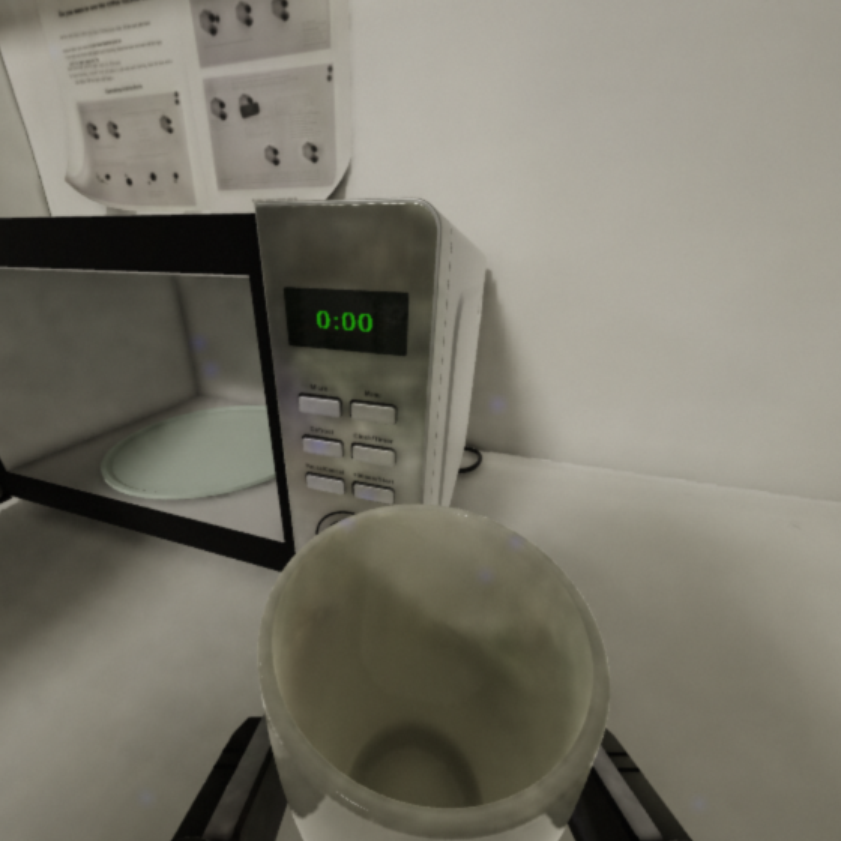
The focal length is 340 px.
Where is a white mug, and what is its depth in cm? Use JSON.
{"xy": [404, 721], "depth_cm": 13.1}
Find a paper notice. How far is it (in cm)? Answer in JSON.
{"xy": [111, 80], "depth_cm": 43.8}
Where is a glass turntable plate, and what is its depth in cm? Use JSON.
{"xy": [143, 457], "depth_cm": 34.3}
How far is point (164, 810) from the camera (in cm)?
15.7
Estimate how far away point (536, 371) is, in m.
0.428
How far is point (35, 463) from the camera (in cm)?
33.5
